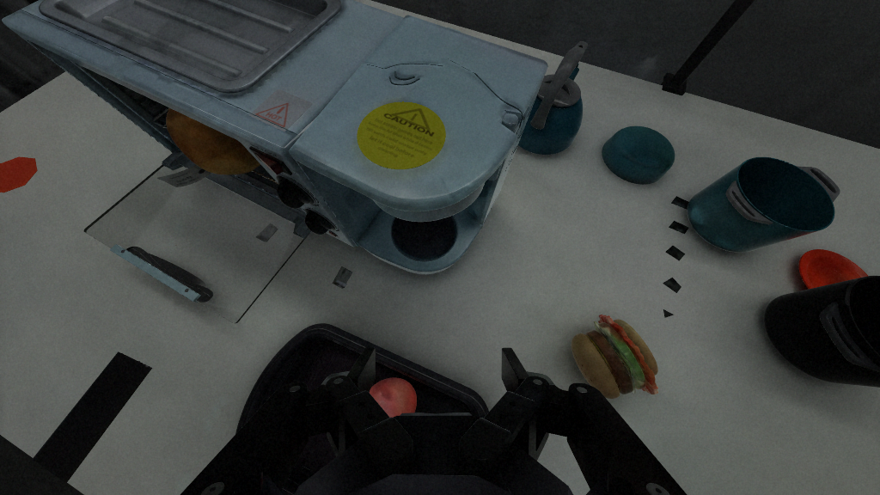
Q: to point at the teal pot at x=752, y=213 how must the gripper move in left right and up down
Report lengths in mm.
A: 380 mm right, then 109 mm up.
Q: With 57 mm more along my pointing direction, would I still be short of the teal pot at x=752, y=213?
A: Yes.
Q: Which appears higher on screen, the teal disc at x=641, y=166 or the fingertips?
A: The teal disc at x=641, y=166.
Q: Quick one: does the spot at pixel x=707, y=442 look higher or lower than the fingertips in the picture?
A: Lower.
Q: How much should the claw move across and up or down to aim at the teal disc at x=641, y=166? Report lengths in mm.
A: 316 mm right, then 190 mm up.
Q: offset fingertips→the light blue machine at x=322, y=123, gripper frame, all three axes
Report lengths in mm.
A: 82 mm left, then 163 mm up, then 9 mm forward.
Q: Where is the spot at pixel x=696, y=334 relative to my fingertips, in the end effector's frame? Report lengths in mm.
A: 333 mm right, then 46 mm down, then 151 mm forward.
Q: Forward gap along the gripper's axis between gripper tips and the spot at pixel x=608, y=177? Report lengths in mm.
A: 258 mm.
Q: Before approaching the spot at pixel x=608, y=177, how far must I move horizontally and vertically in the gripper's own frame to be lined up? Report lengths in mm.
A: 281 mm right, then 179 mm up.
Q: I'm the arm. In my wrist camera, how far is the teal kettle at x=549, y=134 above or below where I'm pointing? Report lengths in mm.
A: 242 mm up.
